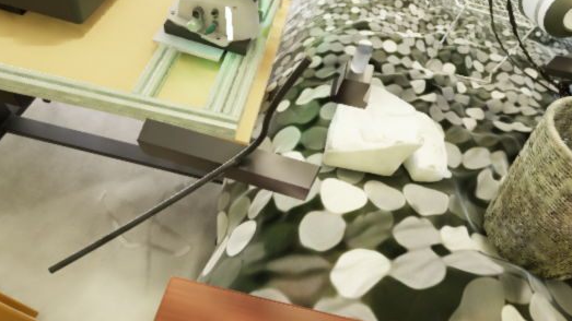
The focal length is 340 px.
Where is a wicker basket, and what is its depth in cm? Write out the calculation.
Pixel: (547, 259)
Opposite edges: (563, 98), (563, 279)
Size in pixels = 279 - 98 = 181 px
Physical size ≈ 32.4 cm
Distance = focal length · physical size / size in pixels = 340 · 32.4 / 181 = 60.9 cm
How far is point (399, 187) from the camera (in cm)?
70.9
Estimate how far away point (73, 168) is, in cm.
145.4
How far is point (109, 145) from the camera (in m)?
1.39
